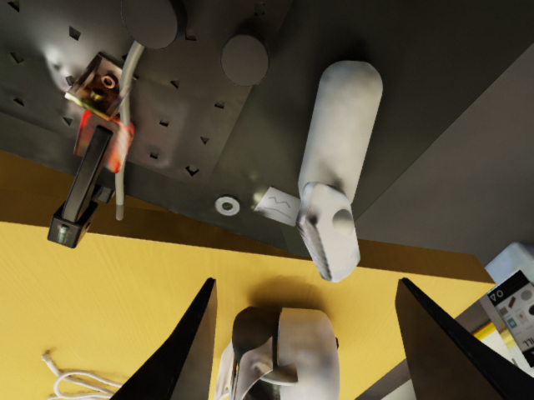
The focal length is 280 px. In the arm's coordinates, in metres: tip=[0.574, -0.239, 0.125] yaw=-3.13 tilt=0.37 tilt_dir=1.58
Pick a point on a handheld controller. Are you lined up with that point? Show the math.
Handheld controller: pixel (329, 197)
Spot straight below the gripper: (288, 143)
Error right in the picture ~ 0.020 m
Error up in the picture ~ -0.007 m
Picture right, in the arm's axes = (cos(yaw), sin(yaw)) = (cos(-3.13), sin(-3.13)) = (-1.000, -0.012)
Picture up, in the arm's axes = (-sin(yaw), cos(yaw)) = (0.012, -1.000)
Move = error right * picture right + error up * picture up = 0.020 * (-1.000, -0.012) + (-0.007) * (0.012, -1.000) = (-0.020, 0.007) m
Target = tip + move = (0.574, -0.239) + (-0.020, 0.007) = (0.554, -0.232) m
Length of the move = sqrt((-0.020)**2 + 0.007**2) = 0.021 m
Lined up (within 0.02 m)? 0.021 >= 0.02, so no
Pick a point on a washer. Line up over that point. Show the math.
Washer: pixel (222, 200)
Spot straight below the gripper: (288, 143)
Error right in the picture ~ -0.049 m
Error up in the picture ~ -0.047 m
Picture right, in the arm's axes = (cos(yaw), sin(yaw)) = (cos(-3.13), sin(-3.13)) = (-1.000, -0.012)
Picture up, in the arm's axes = (-sin(yaw), cos(yaw)) = (0.012, -1.000)
Move = error right * picture right + error up * picture up = -0.049 * (-1.000, -0.012) + (-0.047) * (0.012, -1.000) = (0.048, 0.048) m
Target = tip + move = (0.574, -0.239) + (0.048, 0.048) = (0.622, -0.191) m
Length of the move = sqrt(0.048**2 + 0.048**2) = 0.068 m
Lined up to begin with (within 0.02 m)? 0.068 >= 0.02, so no
